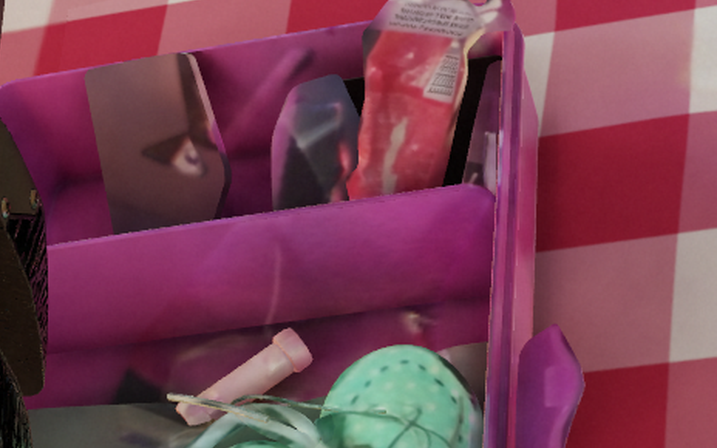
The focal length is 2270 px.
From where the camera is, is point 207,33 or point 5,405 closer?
point 5,405

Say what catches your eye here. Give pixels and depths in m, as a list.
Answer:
- pale pink cylinder (292, 351): 0.643 m
- flat brownish-mauve slab (178, 178): 0.682 m

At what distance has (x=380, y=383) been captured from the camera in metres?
0.577

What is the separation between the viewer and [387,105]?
2.068ft

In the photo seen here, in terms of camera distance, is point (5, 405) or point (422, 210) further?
point (422, 210)

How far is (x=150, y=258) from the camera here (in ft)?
2.140

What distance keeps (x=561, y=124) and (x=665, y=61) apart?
3.7cm

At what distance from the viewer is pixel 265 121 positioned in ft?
2.315

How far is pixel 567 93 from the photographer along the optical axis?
0.692 meters

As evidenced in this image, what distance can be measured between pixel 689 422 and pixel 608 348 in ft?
0.118

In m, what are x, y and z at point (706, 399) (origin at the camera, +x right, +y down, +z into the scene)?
(0.093, 0.047, 0.604)

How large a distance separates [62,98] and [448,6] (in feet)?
0.482

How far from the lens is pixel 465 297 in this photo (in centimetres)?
65.0

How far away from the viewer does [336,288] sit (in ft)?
2.143

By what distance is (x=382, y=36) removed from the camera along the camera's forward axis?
2.055ft

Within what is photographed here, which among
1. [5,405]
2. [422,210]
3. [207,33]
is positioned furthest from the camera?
[207,33]

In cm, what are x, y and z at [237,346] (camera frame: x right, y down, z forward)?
(-3.6, 3.6, 66.7)

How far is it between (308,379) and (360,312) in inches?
1.01
